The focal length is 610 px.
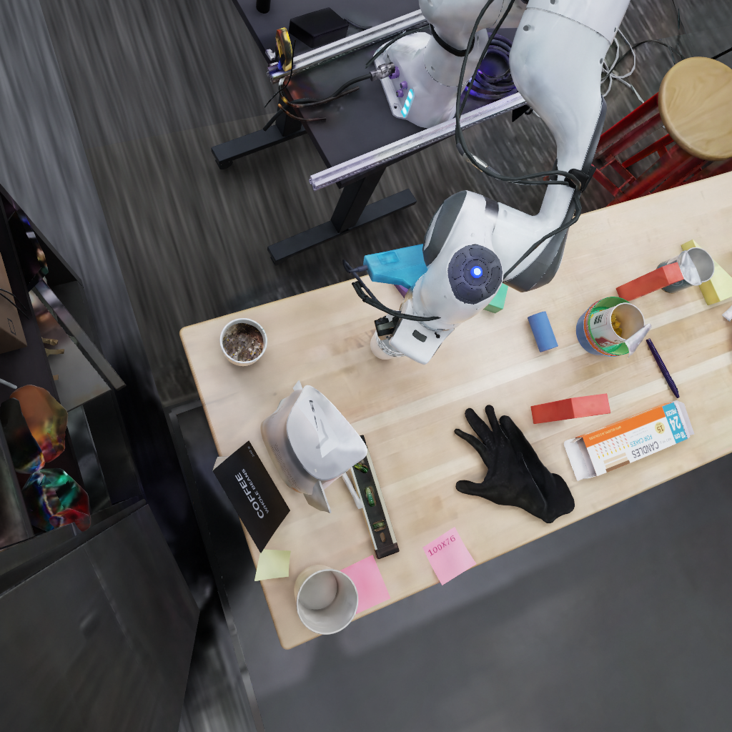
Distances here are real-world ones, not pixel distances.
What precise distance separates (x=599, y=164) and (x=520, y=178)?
2103 millimetres

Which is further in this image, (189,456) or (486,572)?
(486,572)

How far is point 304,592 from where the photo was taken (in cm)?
106.1

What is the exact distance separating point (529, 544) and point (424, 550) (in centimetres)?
125.9

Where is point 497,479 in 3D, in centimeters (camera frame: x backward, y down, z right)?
(-114.9, 21.5, 25.0)

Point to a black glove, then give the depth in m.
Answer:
(525, 480), 1.157 m

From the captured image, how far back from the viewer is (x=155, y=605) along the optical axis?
1.38 m

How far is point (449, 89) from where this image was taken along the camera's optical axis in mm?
1235

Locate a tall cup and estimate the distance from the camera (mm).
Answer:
(331,614), 1027 mm

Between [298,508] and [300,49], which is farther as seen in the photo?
[300,49]

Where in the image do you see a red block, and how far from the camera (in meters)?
(600,401), 1.089 meters

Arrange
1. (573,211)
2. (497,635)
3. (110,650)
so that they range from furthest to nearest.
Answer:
(497,635) > (110,650) > (573,211)

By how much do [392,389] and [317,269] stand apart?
116.2cm

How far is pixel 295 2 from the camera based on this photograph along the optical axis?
1324 mm

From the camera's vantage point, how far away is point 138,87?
219.2cm

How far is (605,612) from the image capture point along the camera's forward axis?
2260 millimetres

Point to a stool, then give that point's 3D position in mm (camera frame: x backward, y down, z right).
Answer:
(708, 91), at (-1866, -847, 1056)

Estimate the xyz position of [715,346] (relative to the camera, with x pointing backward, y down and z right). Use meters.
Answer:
(-1.345, -0.044, 0.777)

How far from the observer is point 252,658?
1.98m

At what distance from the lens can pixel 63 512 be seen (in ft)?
3.62

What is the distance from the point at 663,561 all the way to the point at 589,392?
1465 millimetres
